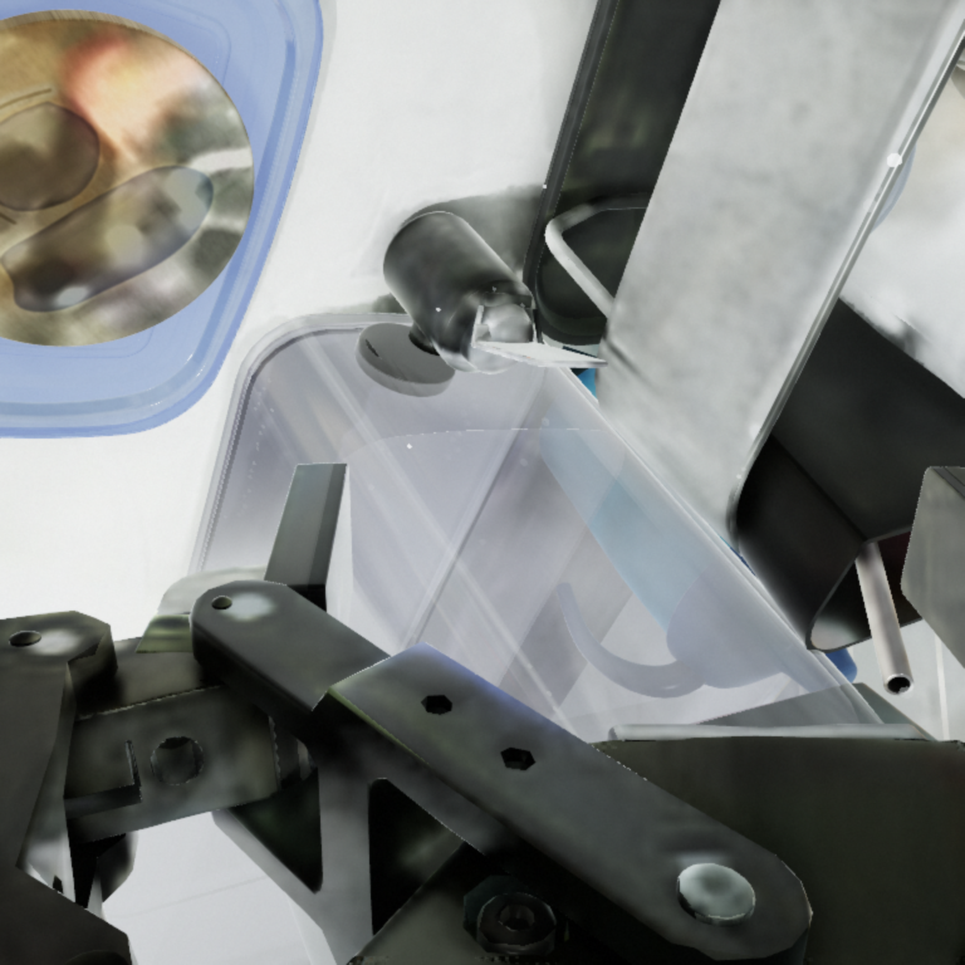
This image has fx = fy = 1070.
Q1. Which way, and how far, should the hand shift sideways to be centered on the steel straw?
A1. right by 7.1 centimetres

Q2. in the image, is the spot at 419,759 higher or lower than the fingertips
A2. lower

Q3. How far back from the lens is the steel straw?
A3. 23.2 centimetres

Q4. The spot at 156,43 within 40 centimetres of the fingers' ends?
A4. yes

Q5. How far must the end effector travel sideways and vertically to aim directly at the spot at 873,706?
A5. right by 9.1 centimetres, down by 10.3 centimetres

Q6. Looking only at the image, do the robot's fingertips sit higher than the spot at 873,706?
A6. yes

